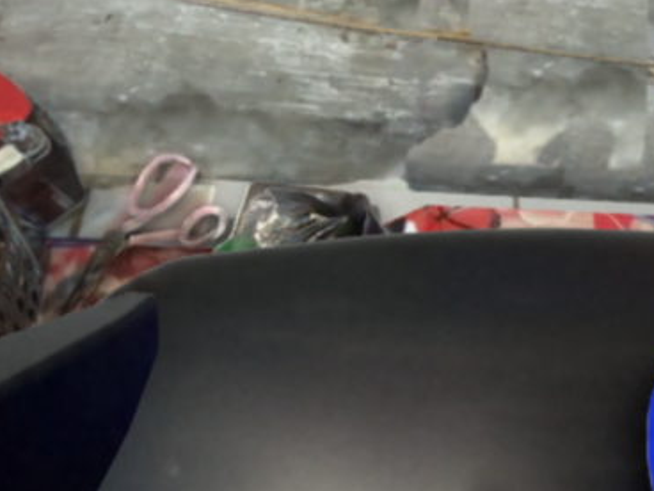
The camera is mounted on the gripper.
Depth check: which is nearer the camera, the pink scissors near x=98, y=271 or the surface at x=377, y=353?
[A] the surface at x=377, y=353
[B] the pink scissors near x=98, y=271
A

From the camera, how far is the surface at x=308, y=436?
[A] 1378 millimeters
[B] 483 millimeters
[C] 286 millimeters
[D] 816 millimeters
C

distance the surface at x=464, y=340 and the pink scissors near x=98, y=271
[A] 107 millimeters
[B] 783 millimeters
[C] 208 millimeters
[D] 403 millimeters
D

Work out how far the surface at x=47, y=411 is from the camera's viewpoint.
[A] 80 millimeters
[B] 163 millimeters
A

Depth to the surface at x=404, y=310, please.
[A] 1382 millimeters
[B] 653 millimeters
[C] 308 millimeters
C

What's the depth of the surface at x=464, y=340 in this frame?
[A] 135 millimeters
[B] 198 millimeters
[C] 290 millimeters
C

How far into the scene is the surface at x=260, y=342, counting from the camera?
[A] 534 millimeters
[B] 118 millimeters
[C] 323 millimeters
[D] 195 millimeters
C

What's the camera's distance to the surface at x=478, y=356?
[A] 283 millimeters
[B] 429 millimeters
A

